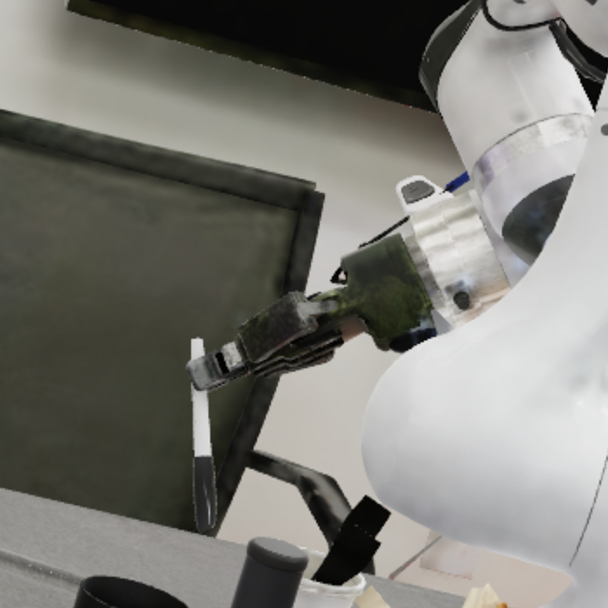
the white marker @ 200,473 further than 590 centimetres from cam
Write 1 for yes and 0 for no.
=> 0
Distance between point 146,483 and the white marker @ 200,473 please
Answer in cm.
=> 133
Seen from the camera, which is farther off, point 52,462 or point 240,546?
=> point 52,462
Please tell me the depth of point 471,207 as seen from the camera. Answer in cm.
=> 238
